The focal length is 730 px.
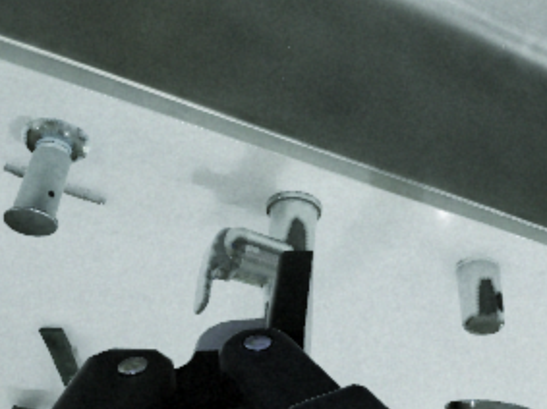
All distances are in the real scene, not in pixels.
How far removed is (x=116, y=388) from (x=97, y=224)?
0.619 m

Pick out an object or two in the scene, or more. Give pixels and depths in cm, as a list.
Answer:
- small cylinder (486, 315): 67.9 cm

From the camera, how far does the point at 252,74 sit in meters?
0.631

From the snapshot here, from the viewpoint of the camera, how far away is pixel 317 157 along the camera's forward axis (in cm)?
62.3

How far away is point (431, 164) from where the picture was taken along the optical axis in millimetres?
671

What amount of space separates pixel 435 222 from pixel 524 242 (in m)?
0.095

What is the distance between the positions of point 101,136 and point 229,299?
281mm

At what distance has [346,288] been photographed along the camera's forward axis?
2.567 ft

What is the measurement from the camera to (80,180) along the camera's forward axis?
656 mm

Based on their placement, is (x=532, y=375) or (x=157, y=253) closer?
(x=157, y=253)

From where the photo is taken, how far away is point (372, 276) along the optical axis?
75.9 cm

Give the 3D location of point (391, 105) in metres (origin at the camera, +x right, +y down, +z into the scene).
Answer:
(0.112, -0.095, 0.685)

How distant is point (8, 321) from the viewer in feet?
2.925

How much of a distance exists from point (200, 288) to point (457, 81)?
0.353m

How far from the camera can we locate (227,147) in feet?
1.981

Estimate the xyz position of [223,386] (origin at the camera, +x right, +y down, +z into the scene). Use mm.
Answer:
(-7, 28, 118)

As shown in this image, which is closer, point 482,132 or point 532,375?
point 482,132
